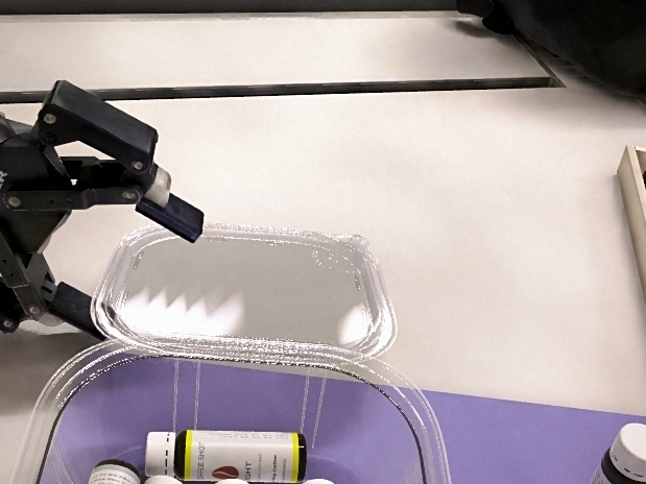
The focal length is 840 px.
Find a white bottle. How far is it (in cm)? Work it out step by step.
Position in the image: (243, 451)
Edges: (174, 455), (306, 457)
Size in the image = √((306 − 174)² + (457 − 455)²) = 132 px
Real size ≈ 6.4 cm
Distance from the camera = focal length × real size / size in the image = 840 × 6.4 / 132 = 40.7 cm
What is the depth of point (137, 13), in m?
0.860
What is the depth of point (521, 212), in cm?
62.8
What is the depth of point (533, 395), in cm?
48.4
